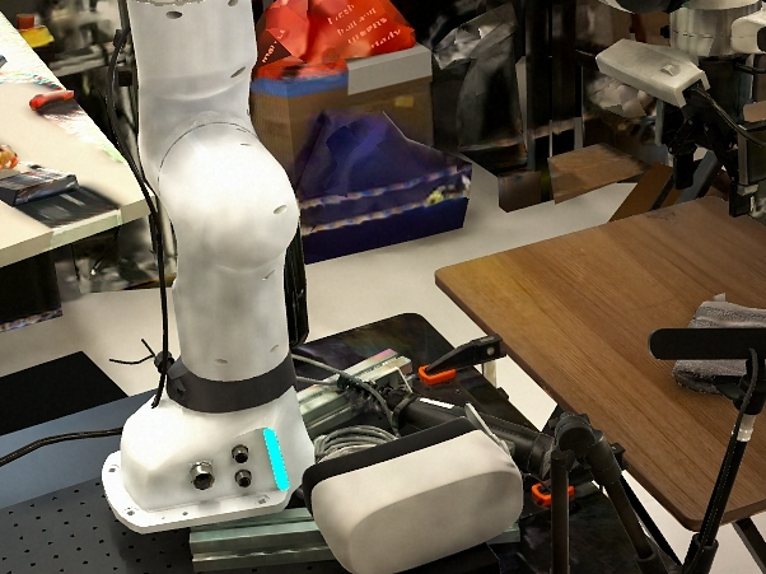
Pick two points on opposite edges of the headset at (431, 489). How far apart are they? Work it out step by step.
True span ≈ 18.9 cm
Endpoints: (321, 534), (511, 458)
Apparent span = √((511 − 321)² + (534 − 458)²) = 205 px
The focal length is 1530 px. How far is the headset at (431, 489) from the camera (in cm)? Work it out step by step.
Distance from the camera = focal length × true span ÷ apparent span = 1530 × 18.9 ÷ 205 = 141.1 cm
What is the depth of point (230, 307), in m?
1.454
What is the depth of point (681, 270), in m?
2.028
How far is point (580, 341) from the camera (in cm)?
189.6
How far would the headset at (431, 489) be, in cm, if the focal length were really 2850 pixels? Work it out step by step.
Distance from the camera = focal length × true span ÷ apparent span = 2850 × 18.9 ÷ 205 = 262.8 cm
